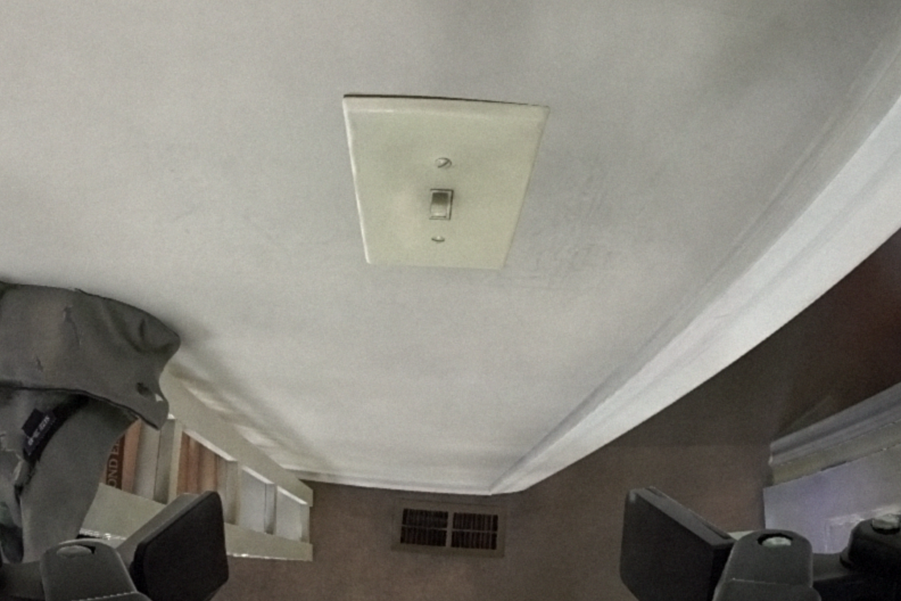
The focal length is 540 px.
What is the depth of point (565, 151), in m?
0.212
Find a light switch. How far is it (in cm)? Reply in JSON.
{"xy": [414, 141], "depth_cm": 20.6}
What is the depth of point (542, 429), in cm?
66.1
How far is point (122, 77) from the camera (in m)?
0.186
